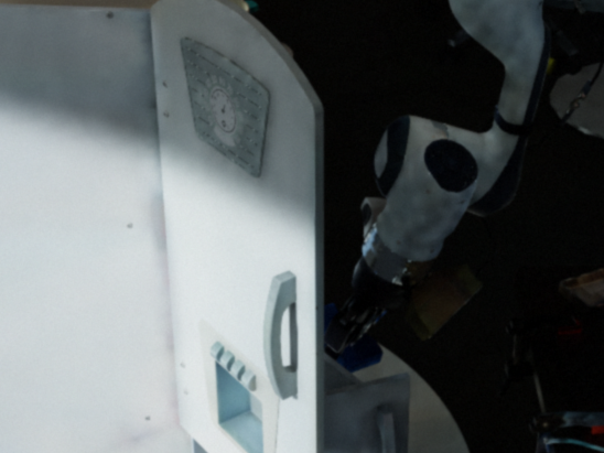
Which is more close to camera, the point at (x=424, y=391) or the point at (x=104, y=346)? point at (x=104, y=346)
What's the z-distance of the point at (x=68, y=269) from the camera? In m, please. 1.40
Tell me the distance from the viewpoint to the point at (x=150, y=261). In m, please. 1.38
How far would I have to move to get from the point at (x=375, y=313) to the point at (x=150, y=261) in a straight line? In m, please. 0.51
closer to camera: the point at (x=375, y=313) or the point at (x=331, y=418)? point at (x=331, y=418)
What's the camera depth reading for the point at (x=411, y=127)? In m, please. 1.69
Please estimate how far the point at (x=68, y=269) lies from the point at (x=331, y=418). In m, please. 0.34
